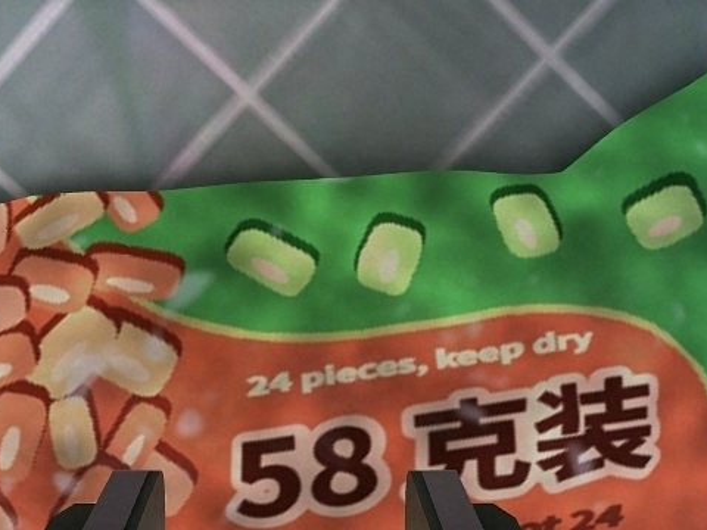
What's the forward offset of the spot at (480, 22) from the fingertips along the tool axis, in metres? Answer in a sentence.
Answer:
The fingertips would draw even with the spot at (480, 22) after a forward move of 0.075 m.
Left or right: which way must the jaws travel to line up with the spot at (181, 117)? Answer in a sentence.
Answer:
The spot at (181, 117) is positioned to the gripper's left.
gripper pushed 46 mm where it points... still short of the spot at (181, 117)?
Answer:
yes
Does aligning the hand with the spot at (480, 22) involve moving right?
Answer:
yes
